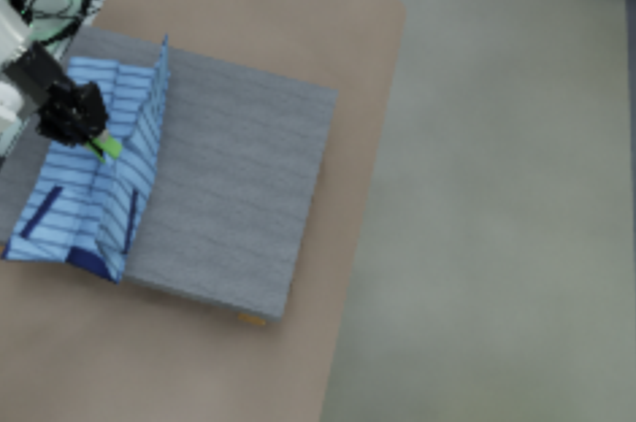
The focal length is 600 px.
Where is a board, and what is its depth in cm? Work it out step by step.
Location: (236, 258)
Edge pixels: (157, 171), (307, 209)
Apparent span = √((307 − 157)² + (209 − 171)²) = 155 px
Real span ≈ 23.9 cm
Depth = focal length × real span / apparent span = 600 × 23.9 / 155 = 92.5 cm
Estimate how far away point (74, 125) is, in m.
0.825
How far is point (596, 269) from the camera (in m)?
2.110
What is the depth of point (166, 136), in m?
0.959
